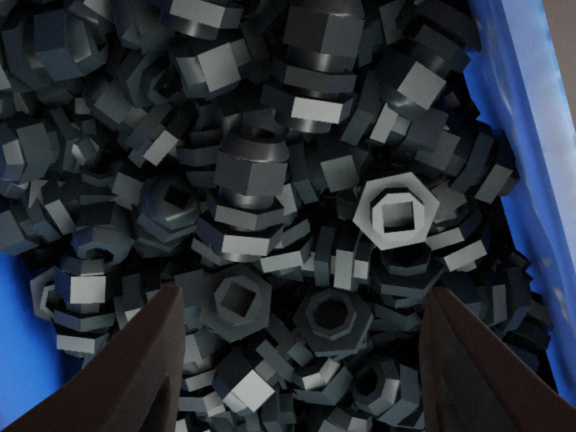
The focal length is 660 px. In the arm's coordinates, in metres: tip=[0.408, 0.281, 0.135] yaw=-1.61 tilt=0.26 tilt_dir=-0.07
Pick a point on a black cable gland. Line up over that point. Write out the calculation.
Black cable gland: at (330, 20)
Going straight down, the gripper lands at: (297, 170)
Error right in the picture ≈ 0.005 m
Error up in the picture ≈ 0.044 m
Picture right, in the arm's axes = (cos(yaw), sin(yaw)) = (cos(-1.61), sin(-1.61)) = (-0.039, -0.999)
Picture up, in the arm's axes = (-sin(yaw), cos(yaw)) = (0.999, -0.039)
Move = error right * picture right + error up * picture up = 0.005 * (-0.039, -0.999) + 0.044 * (0.999, -0.039) = (0.044, -0.007) m
New position = tip + move = (0.408, 0.281) + (0.044, -0.007) = (0.452, 0.274) m
Distance to move = sqrt(0.044^2 + (-0.007)^2) = 0.045 m
Lined up to begin with (within 0.02 m)? 0.045 >= 0.02, so no
